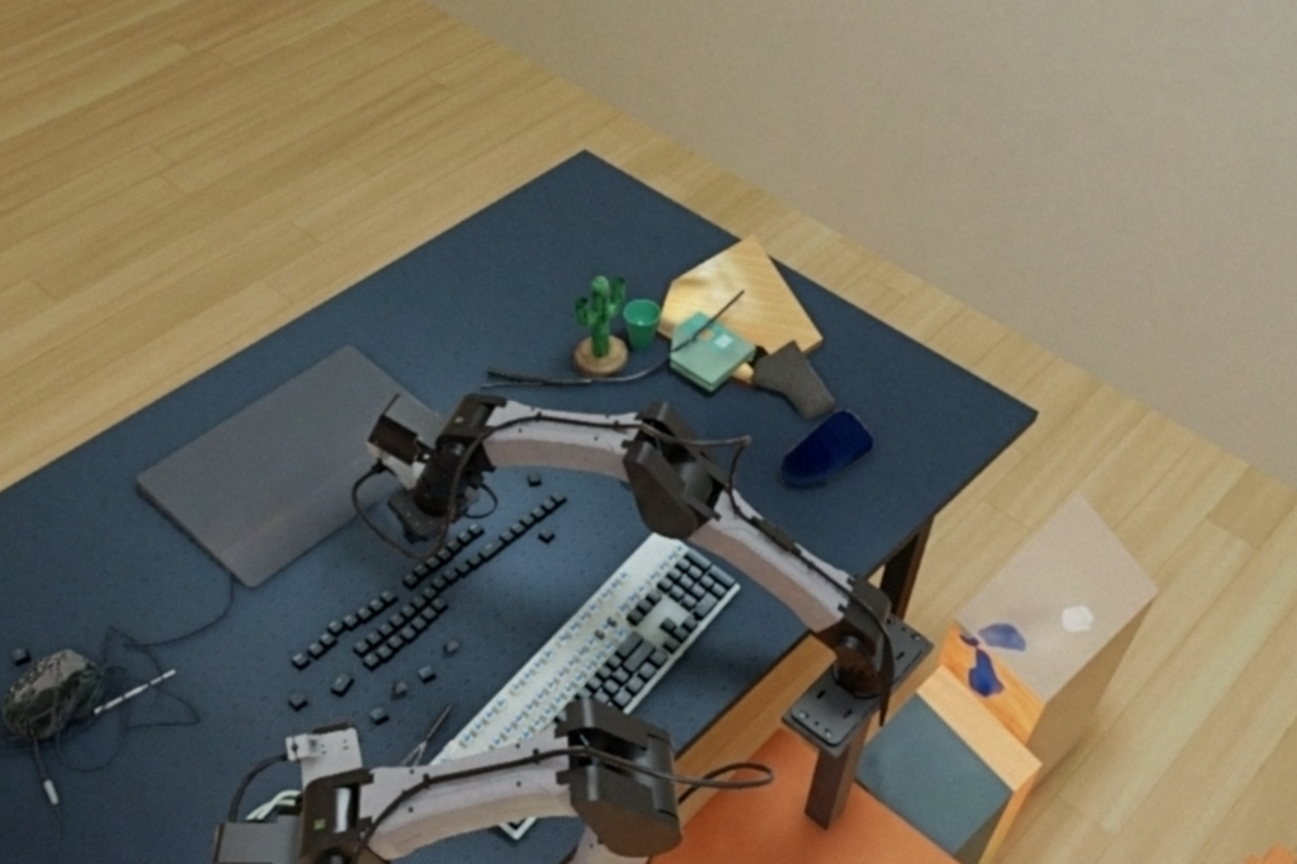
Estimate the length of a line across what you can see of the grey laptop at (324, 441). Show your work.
Physical size ~ 35.3 cm
Endpoints: (191, 536), (402, 387)
Size in the image = sqrt((402 - 191)**2 + (536 - 387)**2) = 258 px
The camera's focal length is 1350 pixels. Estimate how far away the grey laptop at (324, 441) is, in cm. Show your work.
Depth = focal length * physical size / size in the image = 1350 * 35.3 / 258 = 184.7 cm
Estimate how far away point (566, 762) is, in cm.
106.3
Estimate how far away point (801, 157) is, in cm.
335.5
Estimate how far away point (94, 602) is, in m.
1.666
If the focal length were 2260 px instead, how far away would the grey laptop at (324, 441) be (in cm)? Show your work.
Depth = focal length * physical size / size in the image = 2260 * 35.3 / 258 = 309.2 cm
